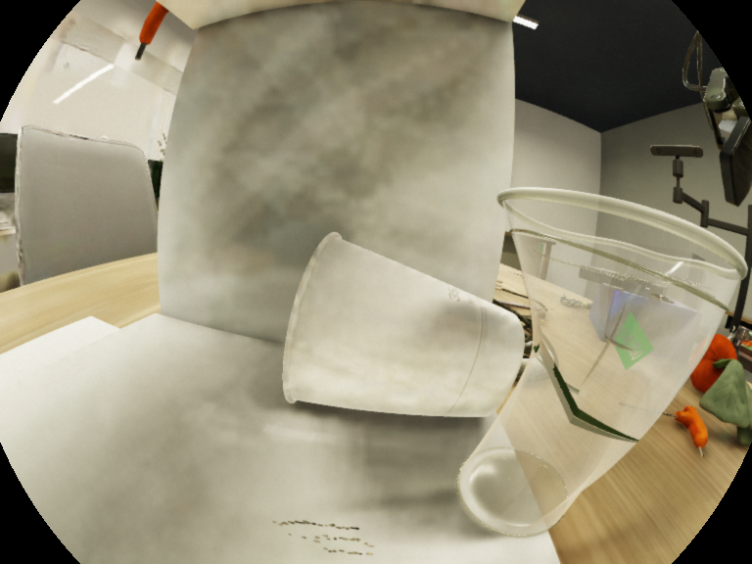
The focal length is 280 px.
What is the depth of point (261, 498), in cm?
7.7
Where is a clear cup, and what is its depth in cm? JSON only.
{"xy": [658, 315], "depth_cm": 3.1}
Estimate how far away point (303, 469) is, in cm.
9.6
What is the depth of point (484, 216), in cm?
17.8
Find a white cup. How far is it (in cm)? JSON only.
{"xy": [398, 312], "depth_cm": 11.6}
